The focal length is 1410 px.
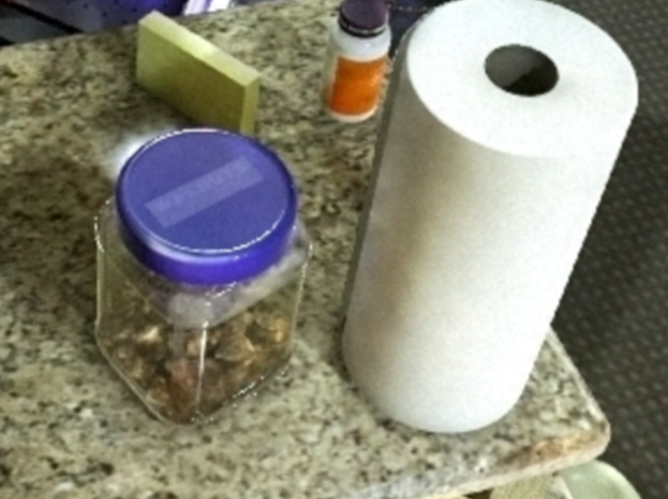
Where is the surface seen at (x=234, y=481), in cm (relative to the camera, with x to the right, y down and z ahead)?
(-6.7, 15.6, 94.8)

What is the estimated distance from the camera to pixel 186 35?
3.690 feet

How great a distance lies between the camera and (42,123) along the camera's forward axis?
1136 mm

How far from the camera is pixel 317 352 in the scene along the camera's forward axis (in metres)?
1.026

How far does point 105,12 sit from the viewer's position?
1550 mm

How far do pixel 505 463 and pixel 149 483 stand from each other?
245 mm

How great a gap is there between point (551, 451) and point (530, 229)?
0.232 m

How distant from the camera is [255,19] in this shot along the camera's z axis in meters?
1.250

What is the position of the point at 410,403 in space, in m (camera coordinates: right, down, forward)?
(0.051, 0.104, 0.974)

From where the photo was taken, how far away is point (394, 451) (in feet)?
3.218

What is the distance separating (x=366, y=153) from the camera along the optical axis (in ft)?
3.805

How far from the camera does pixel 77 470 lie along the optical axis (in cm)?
93.7
